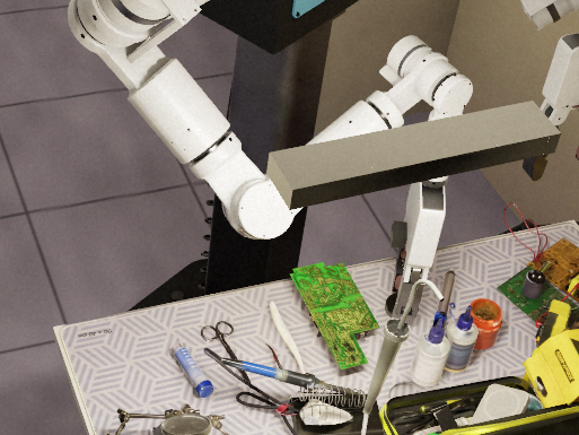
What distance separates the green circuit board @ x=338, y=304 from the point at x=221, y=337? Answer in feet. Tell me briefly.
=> distance from the green circuit board @ x=338, y=304 to the point at x=221, y=337 is roughly 0.7ft
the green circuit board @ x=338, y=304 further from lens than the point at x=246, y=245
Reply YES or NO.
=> NO
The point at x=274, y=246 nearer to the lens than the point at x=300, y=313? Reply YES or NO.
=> NO
